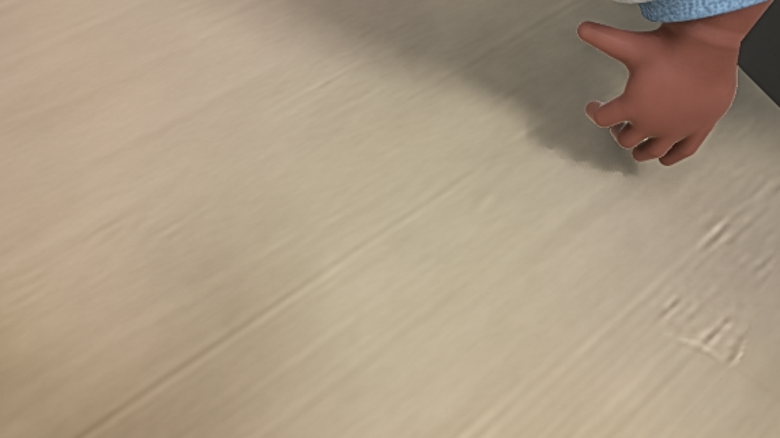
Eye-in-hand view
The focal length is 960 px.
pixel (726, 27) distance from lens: 0.282 m
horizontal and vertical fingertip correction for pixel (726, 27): 0.109 m right; 0.058 m down
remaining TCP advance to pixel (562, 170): 0.178 m
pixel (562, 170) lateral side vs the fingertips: right
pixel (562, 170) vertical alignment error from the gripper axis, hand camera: 0.120 m down
